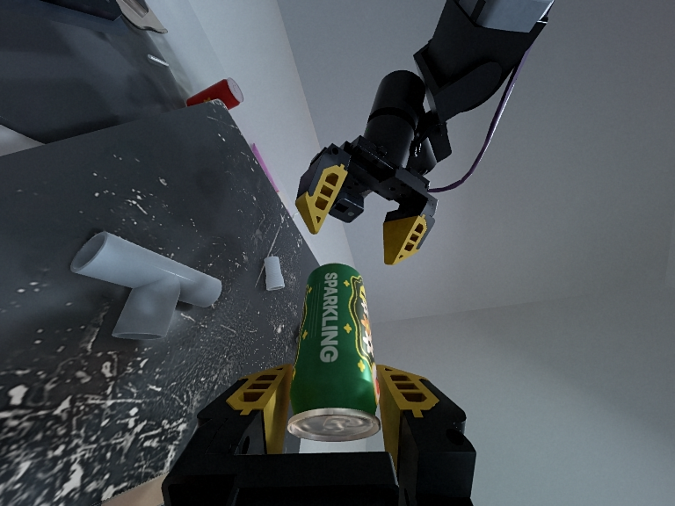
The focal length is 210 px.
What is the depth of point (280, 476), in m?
0.061
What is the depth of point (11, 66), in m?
0.262
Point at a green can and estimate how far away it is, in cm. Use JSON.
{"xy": [347, 393], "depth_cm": 11.1}
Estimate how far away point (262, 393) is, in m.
0.104
